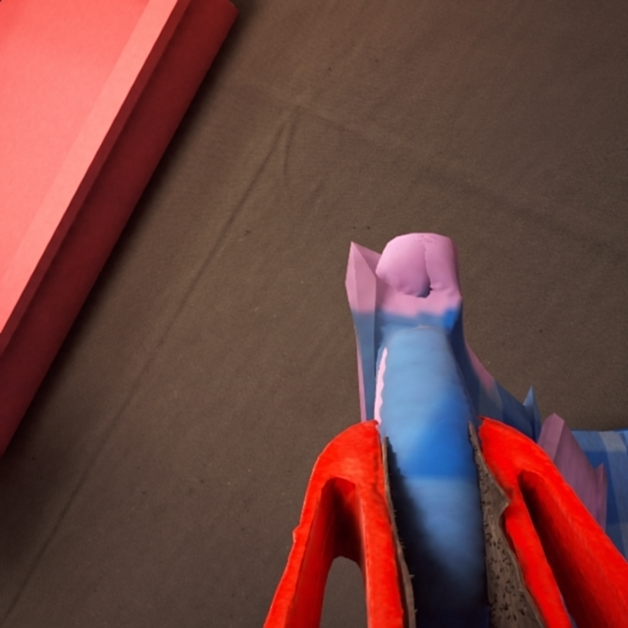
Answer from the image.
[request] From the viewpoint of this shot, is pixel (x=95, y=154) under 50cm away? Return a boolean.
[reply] true
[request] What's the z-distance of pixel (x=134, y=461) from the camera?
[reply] 41.1cm
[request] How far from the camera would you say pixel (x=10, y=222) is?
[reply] 51.8cm
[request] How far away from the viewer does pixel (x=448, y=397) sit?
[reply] 8.8cm
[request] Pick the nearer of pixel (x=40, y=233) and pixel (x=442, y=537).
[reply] pixel (x=442, y=537)
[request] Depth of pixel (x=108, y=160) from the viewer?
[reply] 43.4cm
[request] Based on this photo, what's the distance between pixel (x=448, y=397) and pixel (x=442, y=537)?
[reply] 1.7cm
